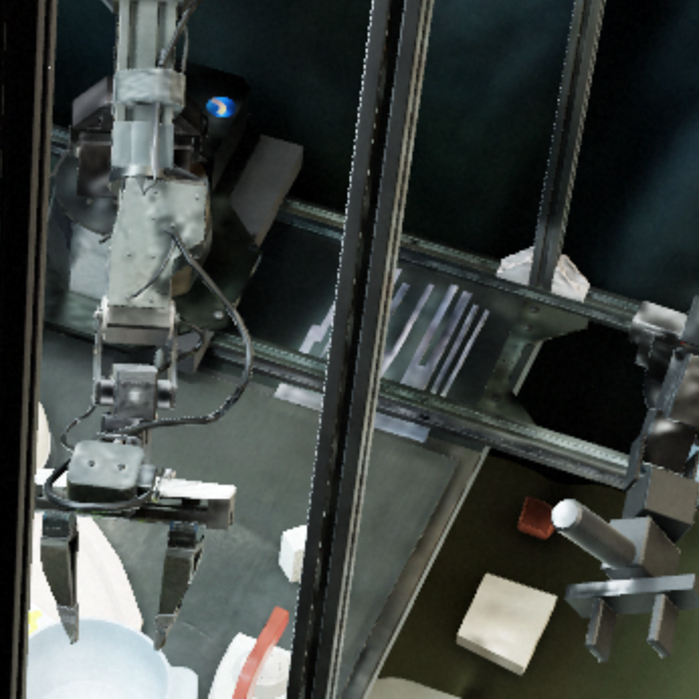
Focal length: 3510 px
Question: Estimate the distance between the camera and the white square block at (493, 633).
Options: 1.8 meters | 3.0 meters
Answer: 3.0 meters

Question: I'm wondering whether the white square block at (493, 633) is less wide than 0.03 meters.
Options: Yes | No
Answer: No

